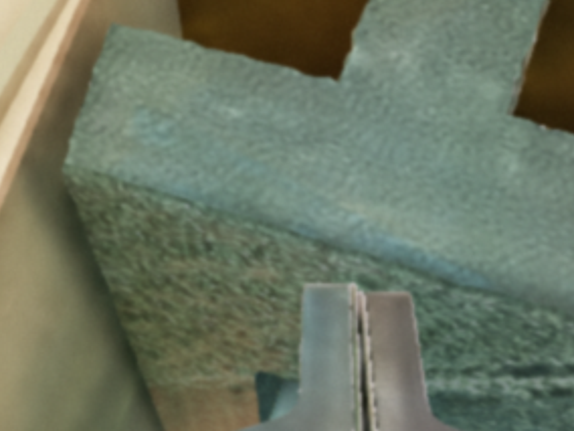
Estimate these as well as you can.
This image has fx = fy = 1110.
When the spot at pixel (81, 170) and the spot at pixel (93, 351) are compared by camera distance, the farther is the spot at pixel (93, 351).
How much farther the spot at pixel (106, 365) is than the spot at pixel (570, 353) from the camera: 11.3 cm.
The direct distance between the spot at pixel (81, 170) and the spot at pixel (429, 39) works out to 8.3 cm.
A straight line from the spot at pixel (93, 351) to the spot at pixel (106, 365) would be 1.7 cm long.
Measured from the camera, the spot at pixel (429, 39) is 25.6 cm away.
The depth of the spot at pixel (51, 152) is 26.4 cm.
